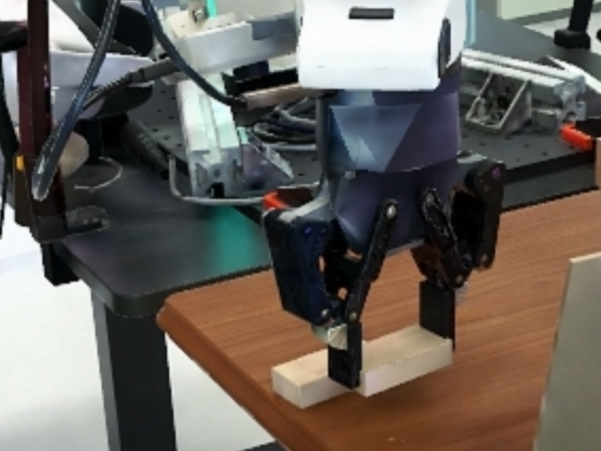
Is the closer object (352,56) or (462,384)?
(352,56)

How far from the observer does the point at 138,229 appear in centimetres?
127.5

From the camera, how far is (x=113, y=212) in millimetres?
1312

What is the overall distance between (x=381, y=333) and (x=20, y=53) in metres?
0.369

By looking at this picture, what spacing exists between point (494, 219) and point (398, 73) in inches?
6.76

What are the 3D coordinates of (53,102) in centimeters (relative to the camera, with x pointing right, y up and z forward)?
(-18.5, 9.2, 126.1)

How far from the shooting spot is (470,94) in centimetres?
144.8

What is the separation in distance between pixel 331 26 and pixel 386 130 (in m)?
0.073

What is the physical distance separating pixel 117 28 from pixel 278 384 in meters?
0.563

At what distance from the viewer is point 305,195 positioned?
1.218 m

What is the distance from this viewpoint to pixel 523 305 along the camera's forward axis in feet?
3.344

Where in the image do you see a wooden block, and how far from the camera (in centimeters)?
(415,356), 89.1 centimeters

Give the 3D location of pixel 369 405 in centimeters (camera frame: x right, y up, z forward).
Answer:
(3.7, -9.7, 91.0)

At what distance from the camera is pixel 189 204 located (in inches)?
51.95

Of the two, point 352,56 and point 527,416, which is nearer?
point 352,56

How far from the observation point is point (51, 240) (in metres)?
1.236

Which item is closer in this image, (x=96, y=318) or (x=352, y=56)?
(x=352, y=56)

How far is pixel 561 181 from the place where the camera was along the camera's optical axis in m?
1.317
